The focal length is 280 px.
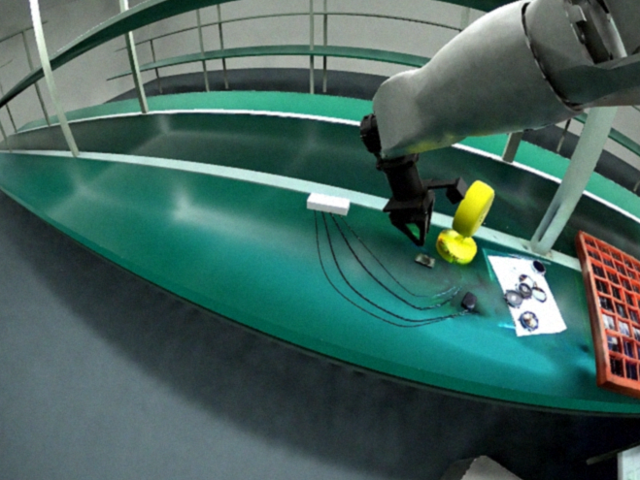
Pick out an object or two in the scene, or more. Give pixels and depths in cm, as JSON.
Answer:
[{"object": "white metal post", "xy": [573, 182], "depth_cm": 44.3}, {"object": "orange tray", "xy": [589, 284], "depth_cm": 47.8}]

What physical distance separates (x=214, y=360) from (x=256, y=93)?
1497mm

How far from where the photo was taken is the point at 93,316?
50.26 inches

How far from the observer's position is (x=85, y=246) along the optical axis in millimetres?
613

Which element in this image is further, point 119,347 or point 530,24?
point 119,347

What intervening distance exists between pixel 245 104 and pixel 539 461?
232.0cm

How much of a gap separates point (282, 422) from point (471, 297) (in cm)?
91.2

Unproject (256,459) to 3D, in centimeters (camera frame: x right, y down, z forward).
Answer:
(-24.6, 85.2, 85.9)

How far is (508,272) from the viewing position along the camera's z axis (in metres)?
0.55

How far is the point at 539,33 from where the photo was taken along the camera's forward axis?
106mm

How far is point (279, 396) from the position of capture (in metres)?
1.06

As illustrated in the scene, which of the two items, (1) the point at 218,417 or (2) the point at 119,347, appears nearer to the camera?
(1) the point at 218,417

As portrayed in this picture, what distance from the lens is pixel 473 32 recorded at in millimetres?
154

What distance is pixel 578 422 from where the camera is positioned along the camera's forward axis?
0.81 meters

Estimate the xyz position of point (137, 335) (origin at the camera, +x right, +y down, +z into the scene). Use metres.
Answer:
(-0.963, 0.492, 1.227)

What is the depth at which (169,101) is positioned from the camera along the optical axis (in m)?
1.62

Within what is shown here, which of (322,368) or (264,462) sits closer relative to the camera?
(264,462)

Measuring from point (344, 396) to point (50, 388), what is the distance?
161.5cm
